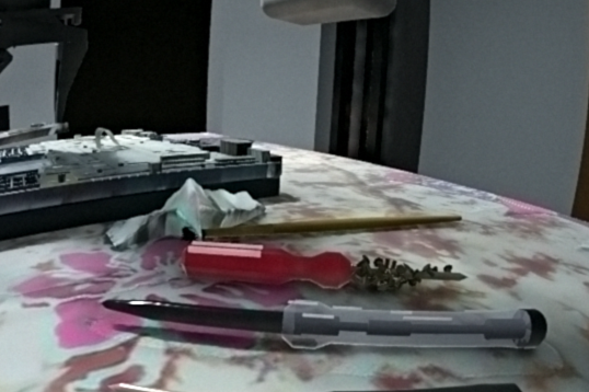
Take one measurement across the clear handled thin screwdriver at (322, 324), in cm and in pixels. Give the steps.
Actual span ~ 1.1 cm
Edge pixels: (322, 345), (324, 303)
Span in pixels = sqrt((324 - 322)**2 + (345 - 303)**2) = 42 px
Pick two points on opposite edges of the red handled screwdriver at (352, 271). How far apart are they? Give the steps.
Actual span ~ 10.3 cm
Edge pixels: (181, 257), (460, 280)
Span in pixels = sqrt((460 - 181)**2 + (280 - 257)**2) = 280 px
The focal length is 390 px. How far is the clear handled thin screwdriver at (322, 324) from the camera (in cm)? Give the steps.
Distance = focal length * actual span / span in pixels = 390 * 1.1 / 42 = 10.2 cm
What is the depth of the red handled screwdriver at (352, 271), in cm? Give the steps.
Distance = focal length * actual span / span in pixels = 390 * 10.3 / 280 = 14.3 cm
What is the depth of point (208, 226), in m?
0.186
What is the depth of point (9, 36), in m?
0.200
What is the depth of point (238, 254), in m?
0.134
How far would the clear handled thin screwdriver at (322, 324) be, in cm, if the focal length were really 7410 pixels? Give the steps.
Distance = focal length * actual span / span in pixels = 7410 * 1.1 / 42 = 194.1 cm
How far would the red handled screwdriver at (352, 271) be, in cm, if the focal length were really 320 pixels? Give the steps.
Distance = focal length * actual span / span in pixels = 320 * 10.3 / 280 = 11.8 cm
